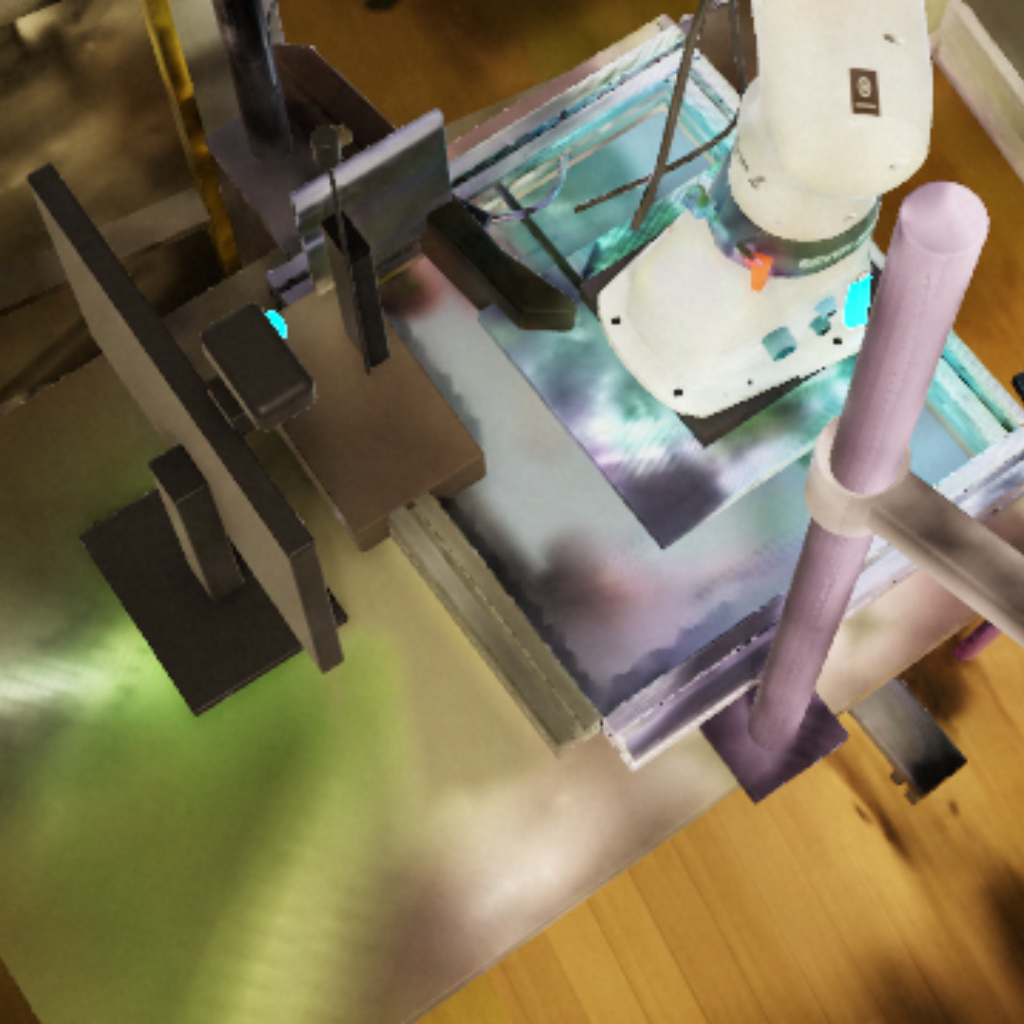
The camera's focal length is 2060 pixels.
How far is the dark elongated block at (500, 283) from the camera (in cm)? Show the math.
True span ≈ 14.0 cm
Edge pixels: (426, 218), (556, 332)
Span in the image = sqrt((556 - 426)^2 + (332 - 218)^2) = 173 px
Distance from the camera = focal length * true span / span in the image = 2060 * 14.0 / 173 = 166.7 cm
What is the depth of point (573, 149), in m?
1.75
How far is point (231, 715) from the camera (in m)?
1.57
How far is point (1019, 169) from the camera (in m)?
2.57
